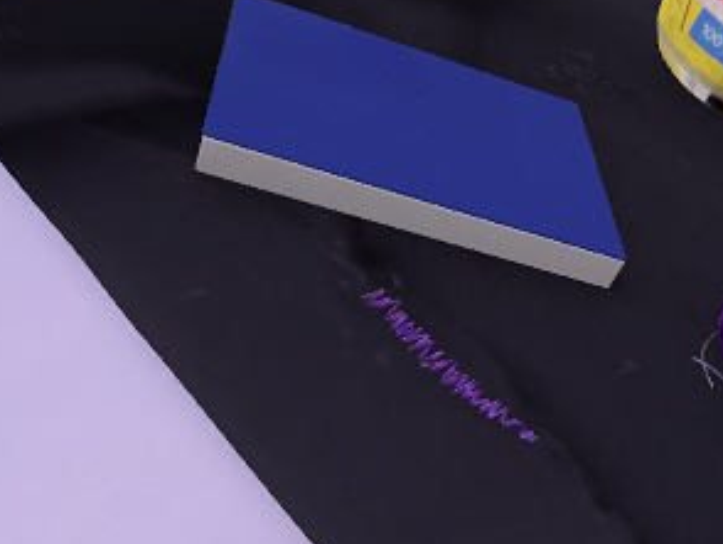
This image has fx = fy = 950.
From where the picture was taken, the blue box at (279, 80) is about 0.207m away.
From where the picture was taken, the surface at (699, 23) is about 0.284m away.
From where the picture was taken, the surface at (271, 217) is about 0.189m away.
